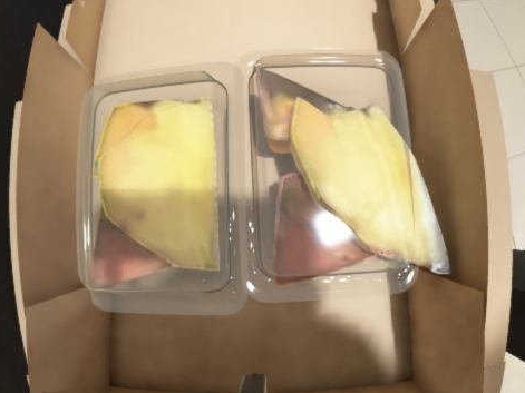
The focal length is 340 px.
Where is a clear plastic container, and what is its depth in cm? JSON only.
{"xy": [333, 193], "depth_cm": 14.3}
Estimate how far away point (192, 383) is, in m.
0.202
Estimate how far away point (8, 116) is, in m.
0.206
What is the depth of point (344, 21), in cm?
19.6
